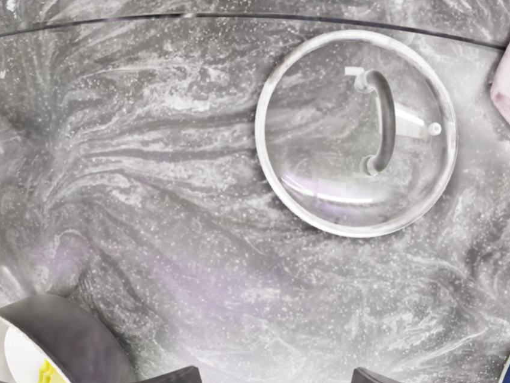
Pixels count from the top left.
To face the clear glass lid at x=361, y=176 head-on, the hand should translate 0.059 metres right and 0.029 metres up.
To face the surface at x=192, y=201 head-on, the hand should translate 0.071 metres left and 0.000 metres up.
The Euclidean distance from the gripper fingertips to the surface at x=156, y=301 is 0.188 metres.
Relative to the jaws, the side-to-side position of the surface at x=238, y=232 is 0.033 metres left.
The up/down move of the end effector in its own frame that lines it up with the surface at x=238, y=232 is 0.022 metres down.
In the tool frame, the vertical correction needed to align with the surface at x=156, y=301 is 0.083 metres down.
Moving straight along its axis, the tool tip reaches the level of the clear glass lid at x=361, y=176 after 0.143 metres.
